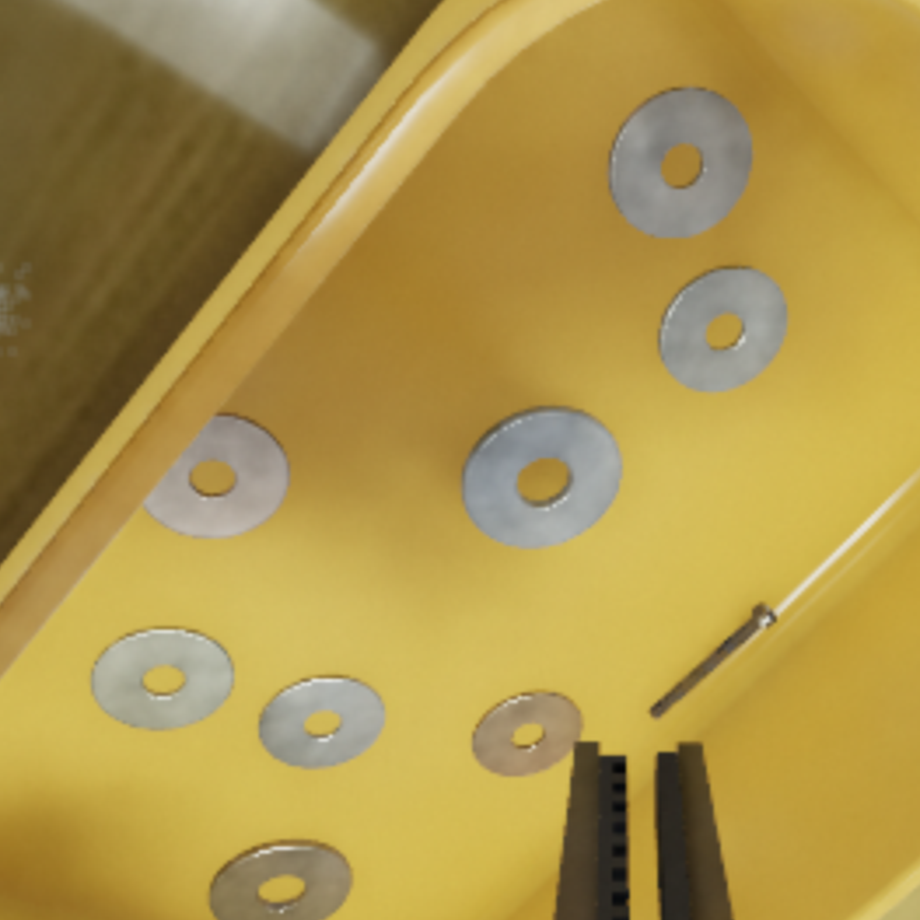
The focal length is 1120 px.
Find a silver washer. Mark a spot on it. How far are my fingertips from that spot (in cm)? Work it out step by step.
Where the fingertips would meet: pixel (638, 781), depth ≈ 16.1 cm
Silver washer: pixel (662, 208), depth ≈ 18.5 cm
Ahead = object depth - fingertip depth = 18.5 - 16.1 = 2.4 cm
Right of the fingertips ≈ 0.5 cm
Down from the fingertips ≈ -8.8 cm
Straight-line distance = sqrt(ahead^2 + right^2 + down^2) = sqrt(2.4^2 + 0.5^2 + (-8.8)^2) = 9.1 cm
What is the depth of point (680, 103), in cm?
17.6
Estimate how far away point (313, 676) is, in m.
0.22
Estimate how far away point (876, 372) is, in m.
0.22
